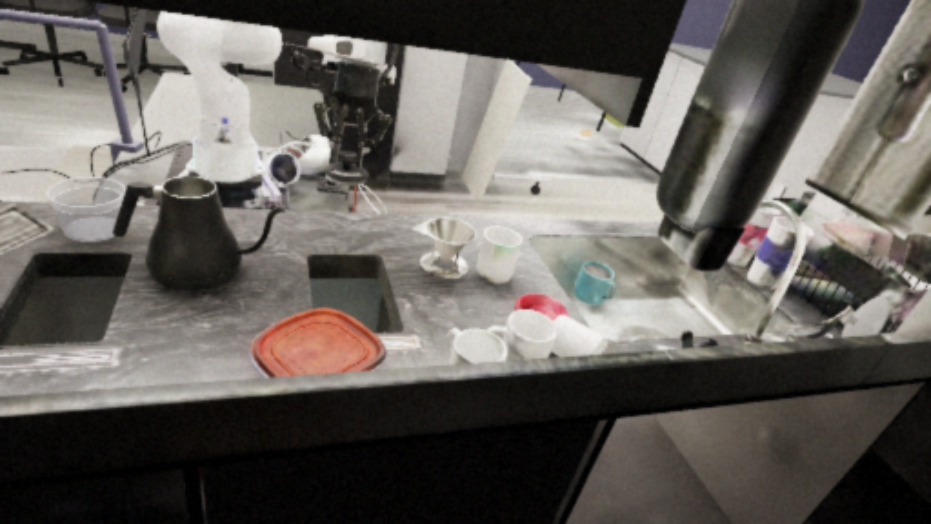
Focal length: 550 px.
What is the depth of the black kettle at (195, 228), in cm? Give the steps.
Physical size ≈ 18.9 cm
Endpoints: (173, 289), (212, 182)
Size in the image = √((212 - 173)² + (289 - 182)²) = 114 px
Depth = focal length · physical size / size in the image = 550 · 18.9 / 114 = 91.2 cm
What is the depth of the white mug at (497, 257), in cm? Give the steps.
Physical size ≈ 11.8 cm
Endpoints: (491, 281), (505, 227)
Size in the image = √((505 - 491)² + (281 - 227)²) = 56 px
Depth = focal length · physical size / size in the image = 550 · 11.8 / 56 = 115.9 cm
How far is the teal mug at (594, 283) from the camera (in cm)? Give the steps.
Physical size ≈ 10.2 cm
Endpoints: (574, 283), (616, 283)
Size in the image = 616 - 574 = 42 px
Depth = focal length · physical size / size in the image = 550 · 10.2 / 42 = 133.6 cm
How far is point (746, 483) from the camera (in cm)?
159.3
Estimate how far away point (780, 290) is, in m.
0.957
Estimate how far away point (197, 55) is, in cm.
119.8
